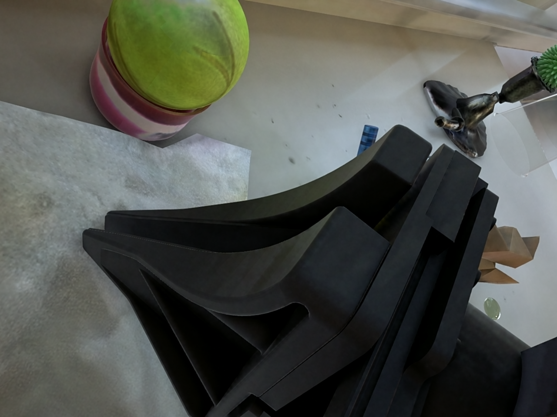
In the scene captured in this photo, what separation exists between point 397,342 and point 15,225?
128mm

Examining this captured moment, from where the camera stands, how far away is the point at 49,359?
158 mm

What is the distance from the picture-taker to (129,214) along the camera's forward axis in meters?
0.15

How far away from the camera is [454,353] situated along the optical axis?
8.0 centimetres

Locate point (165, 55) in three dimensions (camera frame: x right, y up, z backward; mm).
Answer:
(-44, 60, -168)

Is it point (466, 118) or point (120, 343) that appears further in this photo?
point (466, 118)

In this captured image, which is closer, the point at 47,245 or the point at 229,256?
the point at 229,256

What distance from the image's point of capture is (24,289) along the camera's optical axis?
0.14 metres

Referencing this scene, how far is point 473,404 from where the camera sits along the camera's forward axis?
9.3 cm

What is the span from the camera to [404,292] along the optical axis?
0.271ft

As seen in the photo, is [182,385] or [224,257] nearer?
[224,257]

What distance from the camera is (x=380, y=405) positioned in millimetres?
67

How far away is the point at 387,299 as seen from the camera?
0.231 ft

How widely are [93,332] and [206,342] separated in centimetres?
5.9

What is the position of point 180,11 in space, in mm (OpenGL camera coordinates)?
(-37, 75, -164)

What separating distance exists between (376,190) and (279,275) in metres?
0.03
